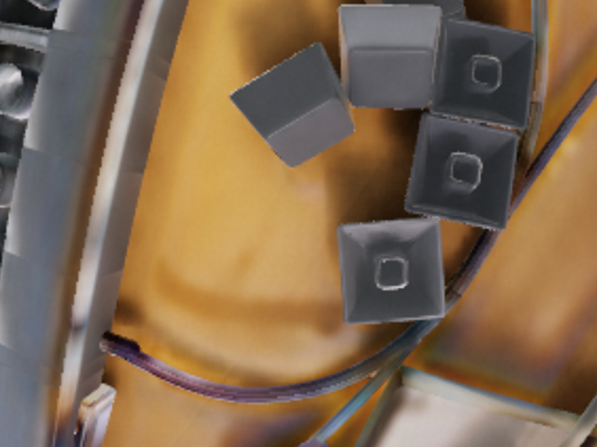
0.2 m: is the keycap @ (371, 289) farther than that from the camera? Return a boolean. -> False
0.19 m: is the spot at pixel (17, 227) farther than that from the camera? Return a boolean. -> False
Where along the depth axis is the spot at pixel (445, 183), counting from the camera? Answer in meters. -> 0.090 m.
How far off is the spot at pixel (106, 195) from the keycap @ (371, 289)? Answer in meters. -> 0.052 m.
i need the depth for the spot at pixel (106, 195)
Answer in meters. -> 0.090 m.
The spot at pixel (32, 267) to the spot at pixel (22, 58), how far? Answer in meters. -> 0.045 m.
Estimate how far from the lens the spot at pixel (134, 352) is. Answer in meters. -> 0.103 m.
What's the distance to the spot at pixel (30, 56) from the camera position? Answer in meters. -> 0.099 m.
